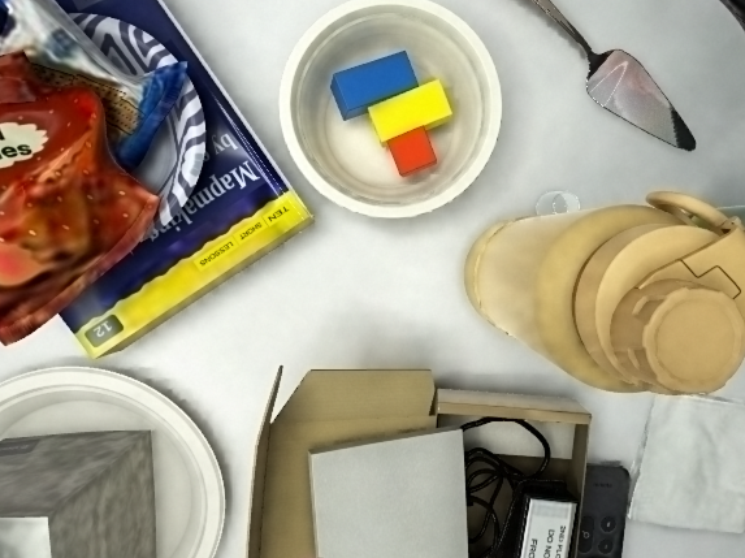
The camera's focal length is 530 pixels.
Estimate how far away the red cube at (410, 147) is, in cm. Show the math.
Physical size ≈ 3.0 cm
Edge pixels: (404, 132), (419, 170)
Size in pixels = √((419 - 404)² + (170 - 132)²) = 41 px
Distance from the camera = focal length · physical size / size in pixels = 530 · 3.0 / 41 = 38.8 cm
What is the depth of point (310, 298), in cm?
43.4
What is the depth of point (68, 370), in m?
0.41
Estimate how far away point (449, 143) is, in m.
0.43
